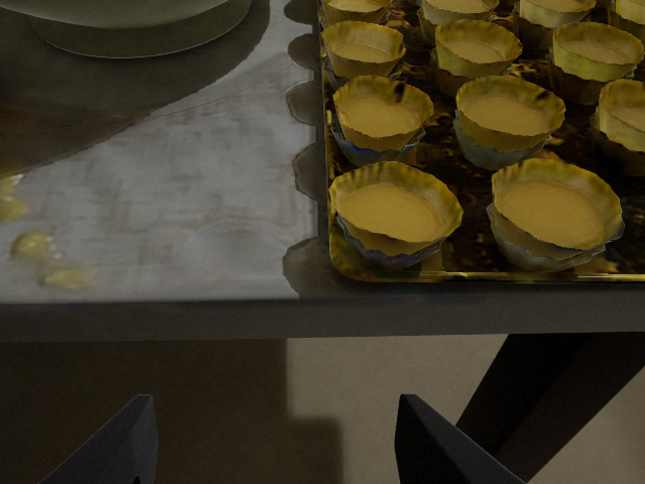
Input: How far away from the fingertips is the filled baking cup seen at <369, 202> (centimetres)? Answer in a sentence.
Output: The filled baking cup seen at <369, 202> is located 10.3 cm from the end effector's fingertips.
Input: Closer to the jaws, the spot at <591, 272> or is it the spot at <356, 243>? Answer in a sentence.
Output: Given the spot at <591, 272> and the spot at <356, 243>, the closer one to the gripper is the spot at <356, 243>.
Input: If the hand keeps moving straight where it points, how far until the fingertips are level with the spot at <593, 211> (centimetres)? Answer in a sentence.
Output: The forward offset of the spot at <593, 211> from the gripper's fingertips along the tool axis is 9.0 cm.
Input: Should the TCP slide left or right to align with the spot at <593, 211>? Answer in a sentence.
Output: Relative to the gripper, the spot at <593, 211> is on the right.
